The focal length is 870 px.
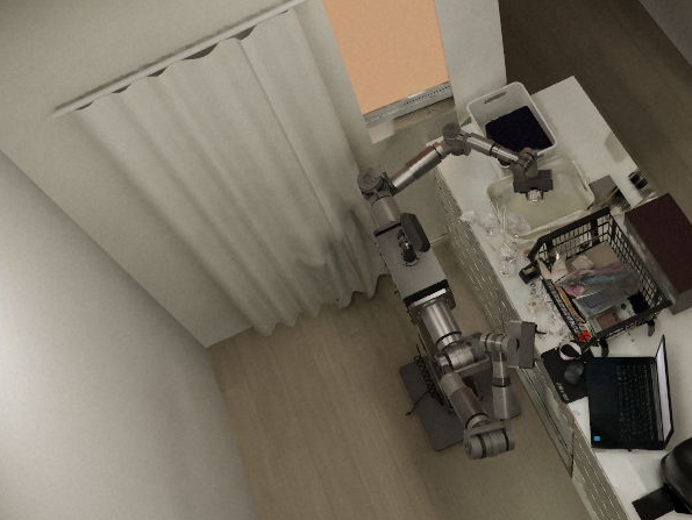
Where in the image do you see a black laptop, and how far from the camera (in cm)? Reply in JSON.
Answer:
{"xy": [643, 391], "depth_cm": 315.9}

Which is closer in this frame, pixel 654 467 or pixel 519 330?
pixel 519 330

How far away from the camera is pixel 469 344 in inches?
118.02

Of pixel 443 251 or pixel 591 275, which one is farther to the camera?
pixel 443 251

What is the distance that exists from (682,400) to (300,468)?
2.069m

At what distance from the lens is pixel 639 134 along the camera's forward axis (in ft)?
16.146

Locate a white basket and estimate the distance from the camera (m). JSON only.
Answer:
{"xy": [501, 108], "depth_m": 3.795}

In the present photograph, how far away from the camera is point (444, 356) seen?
297.9 centimetres

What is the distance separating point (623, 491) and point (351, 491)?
168.6cm

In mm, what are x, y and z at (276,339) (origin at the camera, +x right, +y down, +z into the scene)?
(-388, 440, 4868)

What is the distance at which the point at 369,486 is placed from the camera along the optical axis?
14.401 ft

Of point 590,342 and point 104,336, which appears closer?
point 590,342

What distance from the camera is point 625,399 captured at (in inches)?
124.38

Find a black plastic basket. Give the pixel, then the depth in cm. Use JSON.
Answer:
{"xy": [584, 220], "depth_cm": 324.4}

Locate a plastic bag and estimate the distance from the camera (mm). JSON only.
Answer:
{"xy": [516, 227], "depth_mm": 3465}

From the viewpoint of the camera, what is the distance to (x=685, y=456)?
2819 mm

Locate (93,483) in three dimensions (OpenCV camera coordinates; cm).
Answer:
(-76.7, 67.9, 266.1)

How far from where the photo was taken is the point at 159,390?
374.1 cm

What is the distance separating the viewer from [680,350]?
321.1 cm

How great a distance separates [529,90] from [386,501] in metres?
2.542

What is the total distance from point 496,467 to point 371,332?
0.978 m
